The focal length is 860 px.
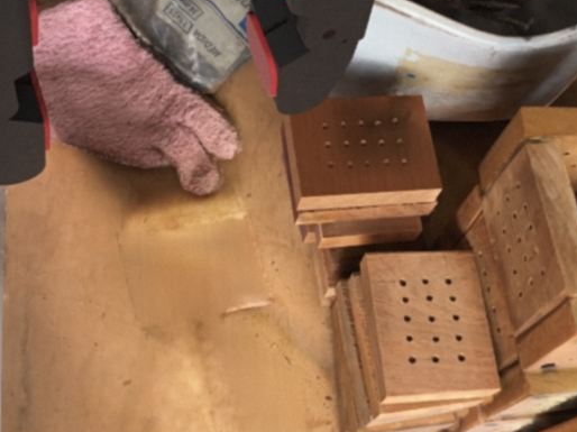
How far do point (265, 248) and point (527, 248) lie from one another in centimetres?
22.4

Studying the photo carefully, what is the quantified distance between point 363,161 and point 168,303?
0.180 m

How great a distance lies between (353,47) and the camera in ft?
1.187

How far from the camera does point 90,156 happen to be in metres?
0.637

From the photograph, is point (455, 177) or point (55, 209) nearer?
point (55, 209)

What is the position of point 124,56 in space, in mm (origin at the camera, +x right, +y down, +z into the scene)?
(-125, -121, 660)

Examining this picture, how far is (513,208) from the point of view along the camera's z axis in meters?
0.469

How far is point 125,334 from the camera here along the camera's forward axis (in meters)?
0.589

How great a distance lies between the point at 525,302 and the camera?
46.3 centimetres

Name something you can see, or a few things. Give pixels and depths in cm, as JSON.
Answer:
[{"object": "wooden block", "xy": [430, 327], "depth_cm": 50.1}, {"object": "pink glove", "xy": [122, 123], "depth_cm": 63.2}]

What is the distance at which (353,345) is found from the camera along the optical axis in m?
0.533

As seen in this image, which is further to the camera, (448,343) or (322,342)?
(322,342)

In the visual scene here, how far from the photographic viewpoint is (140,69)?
65.5 centimetres

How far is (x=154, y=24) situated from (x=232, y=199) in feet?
0.486

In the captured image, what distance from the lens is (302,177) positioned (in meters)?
0.506

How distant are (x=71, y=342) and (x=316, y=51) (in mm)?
315

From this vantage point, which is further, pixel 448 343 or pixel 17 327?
pixel 17 327

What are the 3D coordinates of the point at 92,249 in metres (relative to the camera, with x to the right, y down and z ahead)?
(-0.137, 0.023, 0.609)
